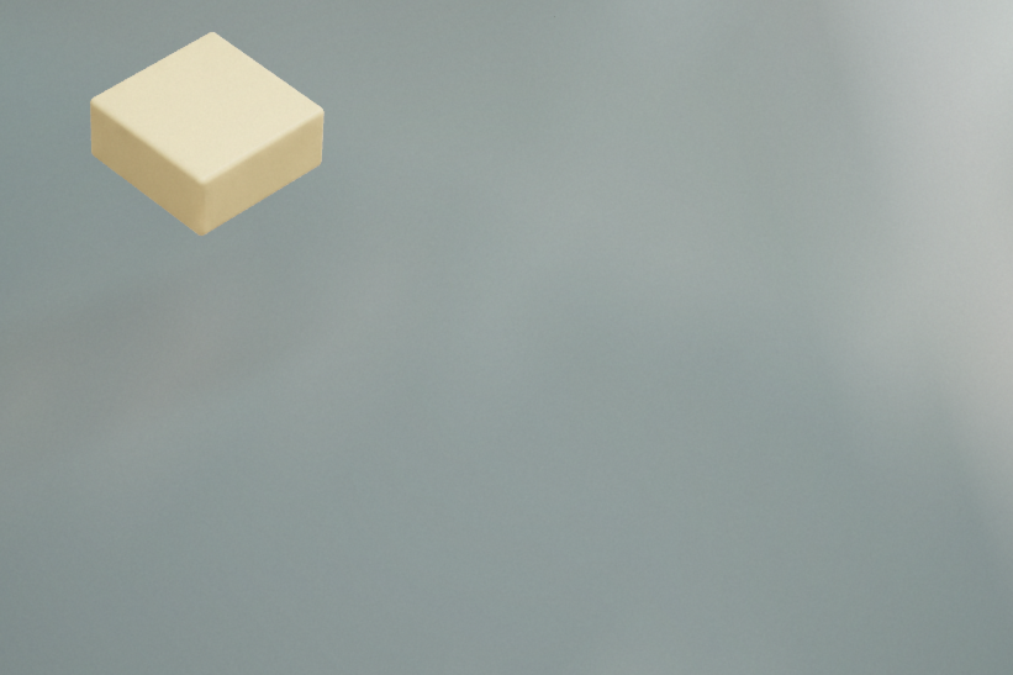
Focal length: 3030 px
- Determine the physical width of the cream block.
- about 32 millimeters
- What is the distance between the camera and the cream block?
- about 515 millimeters
